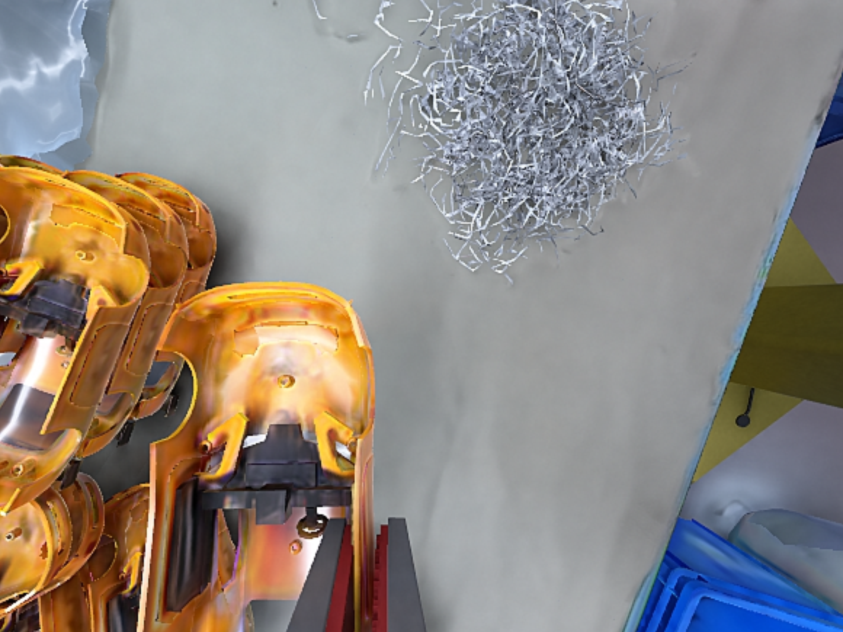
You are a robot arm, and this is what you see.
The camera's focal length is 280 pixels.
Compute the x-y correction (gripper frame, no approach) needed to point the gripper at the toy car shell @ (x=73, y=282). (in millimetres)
left by 130; up by 78
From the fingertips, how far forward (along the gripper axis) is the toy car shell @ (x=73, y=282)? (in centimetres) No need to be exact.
6
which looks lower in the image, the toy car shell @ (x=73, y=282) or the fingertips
the fingertips
